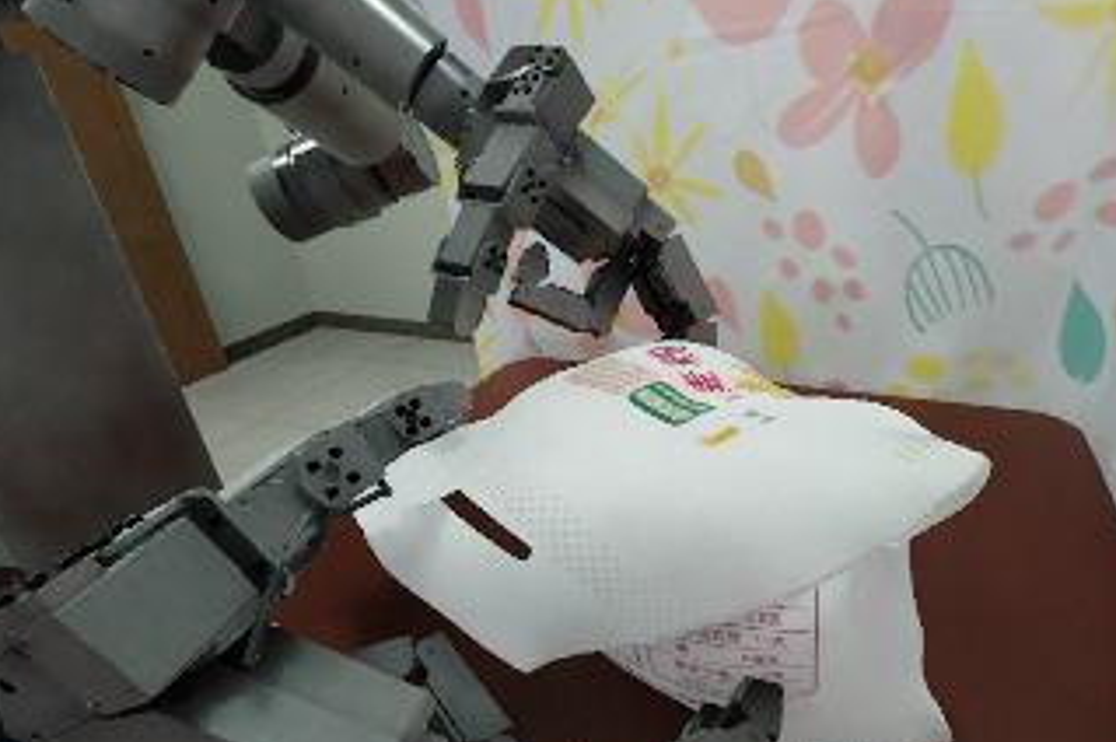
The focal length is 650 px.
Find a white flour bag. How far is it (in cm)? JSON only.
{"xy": [676, 474], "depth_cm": 23.9}
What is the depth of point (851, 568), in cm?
22.9
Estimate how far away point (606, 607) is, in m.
0.245
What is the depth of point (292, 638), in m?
0.183
